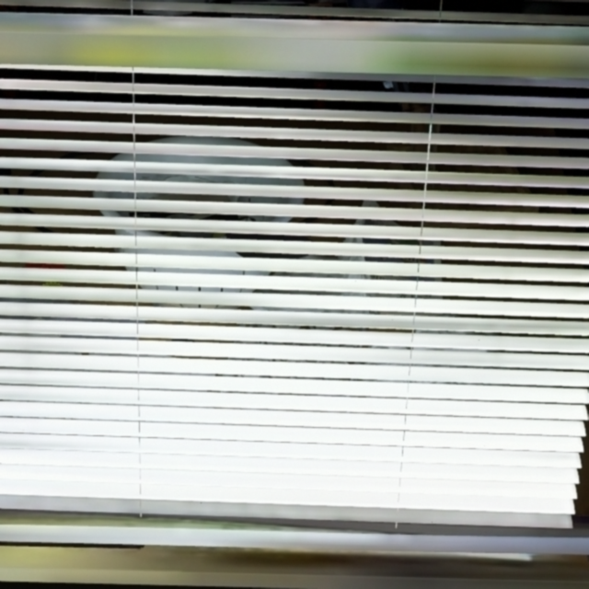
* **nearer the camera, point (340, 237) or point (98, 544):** Point (98, 544).
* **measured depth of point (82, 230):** 246 cm.
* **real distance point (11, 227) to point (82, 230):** 10 cm.
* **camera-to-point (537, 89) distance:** 335 cm.
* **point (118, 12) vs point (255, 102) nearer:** Point (118, 12).
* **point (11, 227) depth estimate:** 246 cm.
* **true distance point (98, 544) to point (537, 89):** 165 cm.
